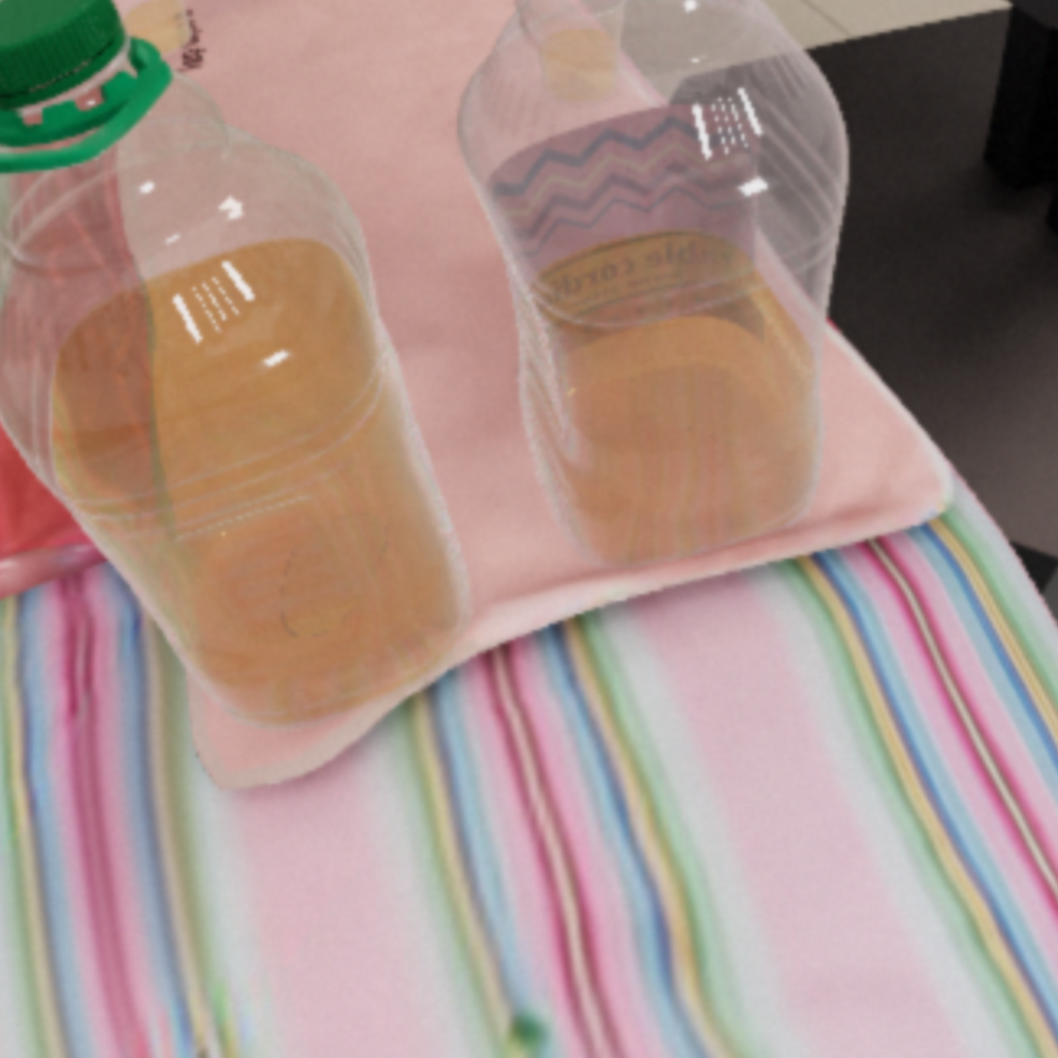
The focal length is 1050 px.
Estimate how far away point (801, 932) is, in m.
0.326
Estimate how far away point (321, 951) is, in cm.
36.2
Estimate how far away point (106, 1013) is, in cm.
35.7
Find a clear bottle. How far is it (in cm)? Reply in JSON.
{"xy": [161, 226], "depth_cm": 25.4}
